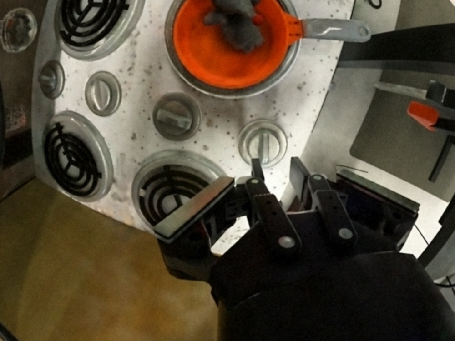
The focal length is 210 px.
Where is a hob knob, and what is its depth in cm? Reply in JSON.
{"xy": [262, 141], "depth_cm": 19.8}
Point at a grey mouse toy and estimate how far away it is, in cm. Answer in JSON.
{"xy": [234, 9], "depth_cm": 12.3}
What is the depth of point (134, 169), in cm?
23.6
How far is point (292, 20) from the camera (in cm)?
13.8
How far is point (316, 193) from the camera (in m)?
0.10
